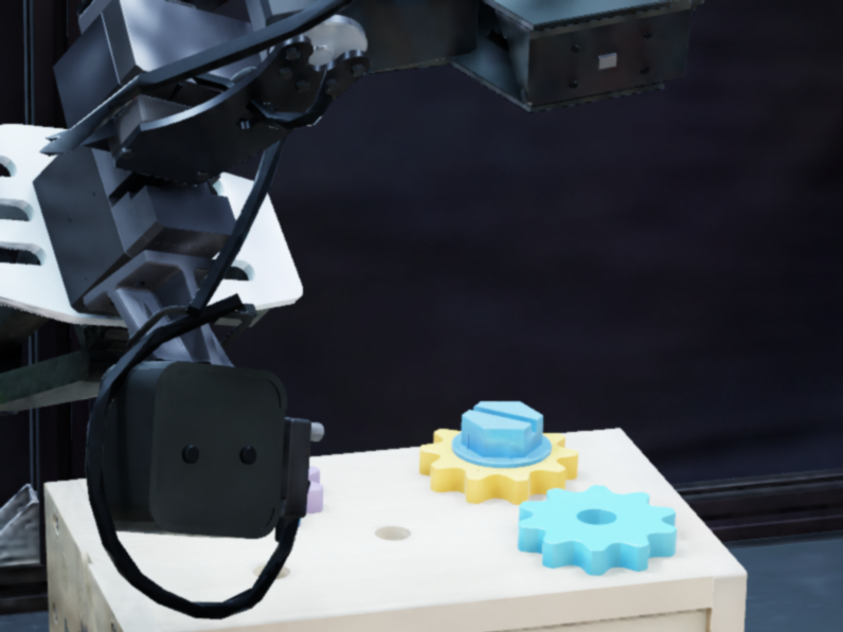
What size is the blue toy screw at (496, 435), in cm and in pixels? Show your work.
Physical size: about 3.0 cm
Endpoints: (457, 435), (541, 435)
Size in pixels = 541 - 457 = 84 px
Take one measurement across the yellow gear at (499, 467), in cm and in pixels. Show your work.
Physical size: about 5.4 cm
Endpoints: (419, 464), (578, 470)
Size in pixels = sqrt((578 - 419)^2 + (470 - 464)^2) = 159 px
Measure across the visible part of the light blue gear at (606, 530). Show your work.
Physical size: about 5.2 cm
Endpoints: (518, 530), (676, 530)
Size in pixels = 676 - 518 = 158 px
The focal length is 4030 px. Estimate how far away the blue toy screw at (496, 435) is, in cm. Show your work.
Distance from the camera = focal length * physical size / size in pixels = 4030 * 3.0 / 84 = 143.9 cm
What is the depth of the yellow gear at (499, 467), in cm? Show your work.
Distance from the camera = focal length * physical size / size in pixels = 4030 * 5.4 / 159 = 136.9 cm
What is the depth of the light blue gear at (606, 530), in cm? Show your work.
Distance from the camera = focal length * physical size / size in pixels = 4030 * 5.2 / 158 = 132.6 cm
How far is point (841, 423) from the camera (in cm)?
166.8
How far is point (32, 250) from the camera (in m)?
1.143
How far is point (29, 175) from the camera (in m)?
1.155
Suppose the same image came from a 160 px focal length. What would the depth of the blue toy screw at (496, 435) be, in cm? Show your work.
Distance from the camera = focal length * physical size / size in pixels = 160 * 3.0 / 84 = 5.7 cm
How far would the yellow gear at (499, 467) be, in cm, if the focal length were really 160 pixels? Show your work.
Distance from the camera = focal length * physical size / size in pixels = 160 * 5.4 / 159 = 5.4 cm
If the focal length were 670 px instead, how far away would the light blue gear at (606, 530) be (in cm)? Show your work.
Distance from the camera = focal length * physical size / size in pixels = 670 * 5.2 / 158 = 22.1 cm
